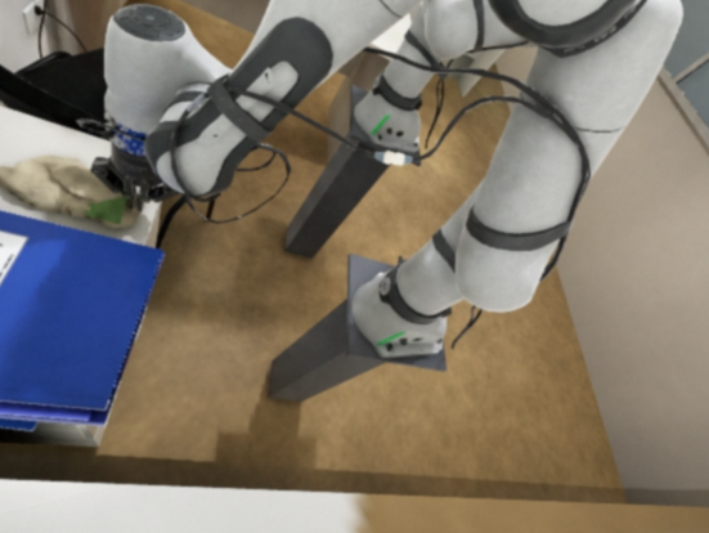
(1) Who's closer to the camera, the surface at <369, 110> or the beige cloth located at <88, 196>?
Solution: the beige cloth located at <88, 196>
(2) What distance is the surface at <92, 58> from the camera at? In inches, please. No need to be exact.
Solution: 43 inches
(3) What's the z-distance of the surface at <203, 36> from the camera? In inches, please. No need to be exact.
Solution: 79 inches
